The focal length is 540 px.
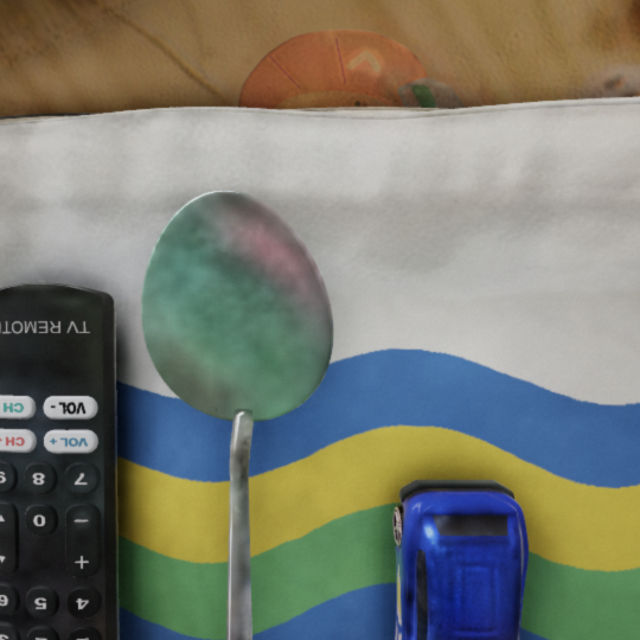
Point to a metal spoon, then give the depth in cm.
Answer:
(221, 282), 10.6 cm

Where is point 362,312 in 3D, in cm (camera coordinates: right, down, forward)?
(1.1, -0.2, 15.3)

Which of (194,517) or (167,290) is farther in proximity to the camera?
(194,517)

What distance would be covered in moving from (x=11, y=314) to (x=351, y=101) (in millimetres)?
109

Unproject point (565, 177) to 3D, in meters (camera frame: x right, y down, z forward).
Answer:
(0.062, -0.036, 0.148)

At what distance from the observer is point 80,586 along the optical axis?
131 mm

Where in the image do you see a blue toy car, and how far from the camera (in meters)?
(479, 546), 0.131 meters

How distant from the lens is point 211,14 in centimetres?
15.7

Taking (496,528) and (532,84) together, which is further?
(532,84)

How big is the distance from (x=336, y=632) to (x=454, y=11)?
0.583 ft

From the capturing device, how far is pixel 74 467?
0.434ft

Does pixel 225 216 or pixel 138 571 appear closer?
pixel 225 216

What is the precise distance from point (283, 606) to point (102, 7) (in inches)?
6.96

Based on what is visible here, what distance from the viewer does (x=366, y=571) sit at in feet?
0.500

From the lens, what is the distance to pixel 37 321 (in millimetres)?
135

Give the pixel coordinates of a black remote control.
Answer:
(59, 430)

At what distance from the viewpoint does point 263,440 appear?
146 mm

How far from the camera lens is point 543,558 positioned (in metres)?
0.156

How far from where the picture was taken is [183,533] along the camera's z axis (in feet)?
0.468
